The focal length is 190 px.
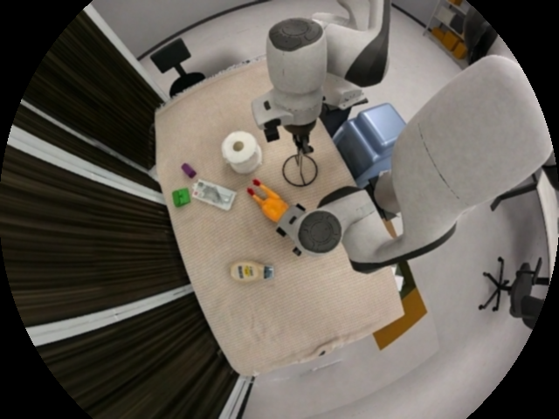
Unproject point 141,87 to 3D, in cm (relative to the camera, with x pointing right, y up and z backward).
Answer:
(-88.3, 78.2, -84.4)

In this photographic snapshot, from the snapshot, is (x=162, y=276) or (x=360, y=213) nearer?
(x=360, y=213)

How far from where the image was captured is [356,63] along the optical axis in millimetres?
214

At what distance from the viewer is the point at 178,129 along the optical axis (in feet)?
2.598

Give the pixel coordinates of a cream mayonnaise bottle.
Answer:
(248, 276)

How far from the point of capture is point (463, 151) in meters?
0.086

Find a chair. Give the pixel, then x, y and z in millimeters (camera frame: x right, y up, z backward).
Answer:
(175, 58), at (-749, 1087, -941)

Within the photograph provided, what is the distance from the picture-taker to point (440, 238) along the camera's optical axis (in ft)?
0.529

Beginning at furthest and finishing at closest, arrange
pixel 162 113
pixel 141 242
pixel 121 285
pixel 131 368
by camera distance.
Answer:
pixel 162 113 > pixel 141 242 > pixel 121 285 > pixel 131 368

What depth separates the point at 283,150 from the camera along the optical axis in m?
0.719

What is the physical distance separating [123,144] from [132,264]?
998mm

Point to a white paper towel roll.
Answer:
[244,161]

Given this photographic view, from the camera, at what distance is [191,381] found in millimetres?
494

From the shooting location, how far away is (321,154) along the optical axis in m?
0.702

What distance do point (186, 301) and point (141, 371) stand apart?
1.735 ft

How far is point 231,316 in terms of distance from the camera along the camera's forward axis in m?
0.632

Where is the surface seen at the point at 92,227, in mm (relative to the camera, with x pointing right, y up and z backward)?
(-733, -70, -501)

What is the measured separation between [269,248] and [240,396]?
73.7 cm

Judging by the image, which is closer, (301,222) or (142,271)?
(301,222)

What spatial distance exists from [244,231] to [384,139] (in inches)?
25.71

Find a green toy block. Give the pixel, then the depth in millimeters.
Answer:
(183, 195), 711 millimeters

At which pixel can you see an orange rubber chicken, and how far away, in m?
[277,210], 0.621 m
